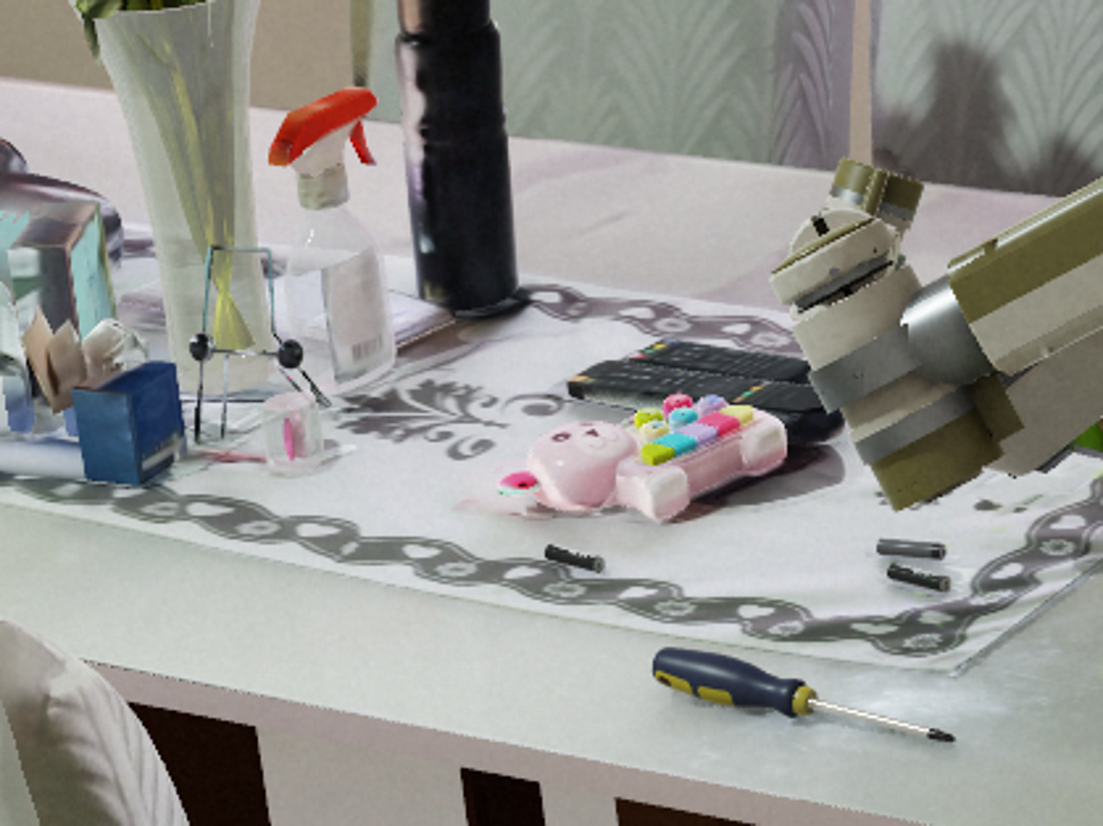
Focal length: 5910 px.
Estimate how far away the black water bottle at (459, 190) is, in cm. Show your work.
Actual size ≈ 19.2 cm
Edges: (446, 39), (471, 310)
Apparent size = √((471 - 446)² + (310 - 39)²) = 272 px
Distance from the camera = focal length × actual size / apparent size = 5910 × 19.2 / 272 = 417.2 cm
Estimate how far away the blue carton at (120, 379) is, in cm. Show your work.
Actual size ≈ 7.9 cm
Edges: (53, 414), (160, 360)
Apparent size = √((160 - 53)² + (414 - 360)²) = 120 px
Distance from the camera = focal length × actual size / apparent size = 5910 × 7.9 / 120 = 389.1 cm
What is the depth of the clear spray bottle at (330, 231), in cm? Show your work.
Actual size ≈ 17.1 cm
Edges: (320, 139), (348, 389)
Apparent size = √((348 - 320)² + (389 - 139)²) = 252 px
Distance from the camera = focal length × actual size / apparent size = 5910 × 17.1 / 252 = 401.0 cm
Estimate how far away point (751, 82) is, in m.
4.505
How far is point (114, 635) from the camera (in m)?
3.645
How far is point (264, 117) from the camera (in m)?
4.538
